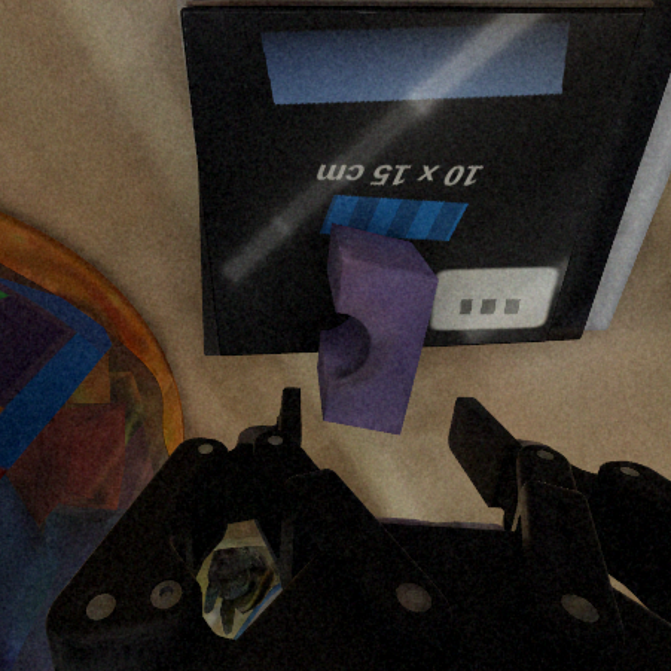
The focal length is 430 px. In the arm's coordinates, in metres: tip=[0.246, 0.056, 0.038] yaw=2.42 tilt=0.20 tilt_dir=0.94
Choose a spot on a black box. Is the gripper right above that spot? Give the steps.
Black box: pixel (473, 191)
Where the gripper would land: (371, 401)
Gap right in the picture ≈ 0.037 m
Gap up in the picture ≈ 0.074 m
Picture right, in the arm's axes = (cos(yaw), sin(yaw)) = (cos(2.42), sin(2.42)) = (-0.751, 0.661)
Picture up, in the arm's axes = (-sin(yaw), cos(yaw)) = (-0.661, -0.751)
Move = gap right * picture right + gap up * picture up = 0.037 * (-0.751, 0.661) + 0.074 * (-0.661, -0.751) = (-0.077, -0.031) m
Goal = tip + move = (0.246, 0.056) + (-0.077, -0.031) = (0.169, 0.025) m
Distance to move = sqrt((-0.077)^2 + (-0.031)^2) = 0.083 m
Lined up (within 0.02 m)? 0.083 >= 0.02, so no
